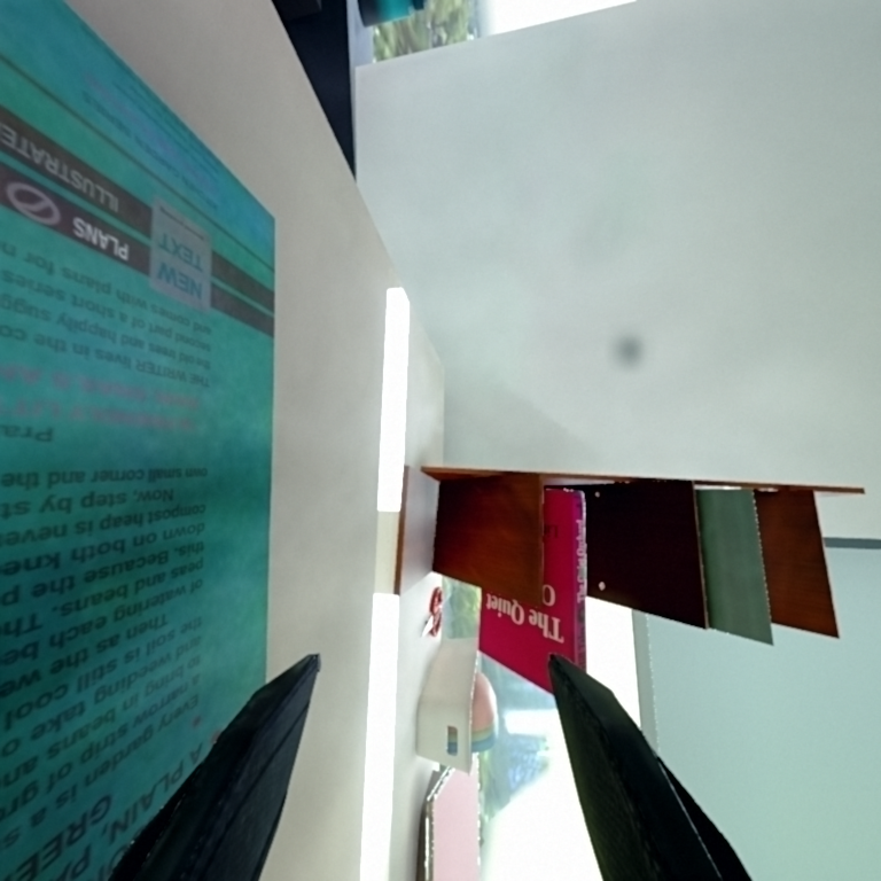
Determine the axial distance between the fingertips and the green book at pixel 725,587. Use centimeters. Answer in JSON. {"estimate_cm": 23.7}
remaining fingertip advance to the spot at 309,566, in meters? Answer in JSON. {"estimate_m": 0.135}
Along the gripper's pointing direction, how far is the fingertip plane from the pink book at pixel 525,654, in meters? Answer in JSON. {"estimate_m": 0.256}
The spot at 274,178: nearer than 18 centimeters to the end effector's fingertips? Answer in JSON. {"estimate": false}
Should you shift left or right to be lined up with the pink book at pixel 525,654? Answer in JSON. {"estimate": "right"}
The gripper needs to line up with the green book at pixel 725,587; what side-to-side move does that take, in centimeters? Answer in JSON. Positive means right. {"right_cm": 32.7}
